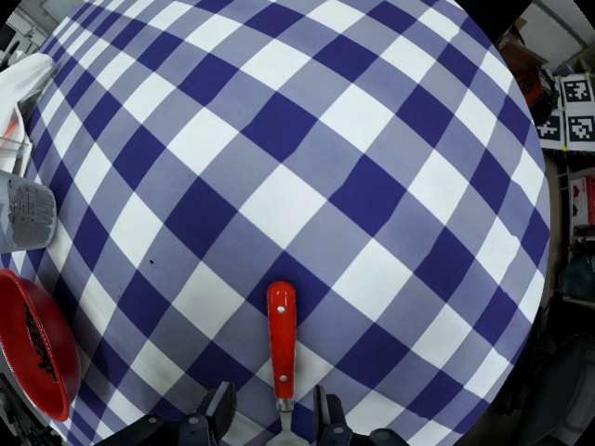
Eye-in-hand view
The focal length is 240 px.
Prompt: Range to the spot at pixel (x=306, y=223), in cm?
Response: 15.7

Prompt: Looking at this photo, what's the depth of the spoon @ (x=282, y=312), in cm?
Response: 14.0

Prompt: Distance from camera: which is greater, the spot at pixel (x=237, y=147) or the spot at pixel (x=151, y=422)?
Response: spot at pixel (x=237, y=147)

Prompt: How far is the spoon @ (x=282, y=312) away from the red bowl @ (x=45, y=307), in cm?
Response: 21.2

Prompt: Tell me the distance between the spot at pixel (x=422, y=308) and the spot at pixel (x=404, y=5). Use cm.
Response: 29.6

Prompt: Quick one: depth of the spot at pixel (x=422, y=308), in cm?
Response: 15.2

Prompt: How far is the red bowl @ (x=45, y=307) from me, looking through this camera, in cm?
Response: 12.1

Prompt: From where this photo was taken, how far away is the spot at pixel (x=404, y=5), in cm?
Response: 16.9

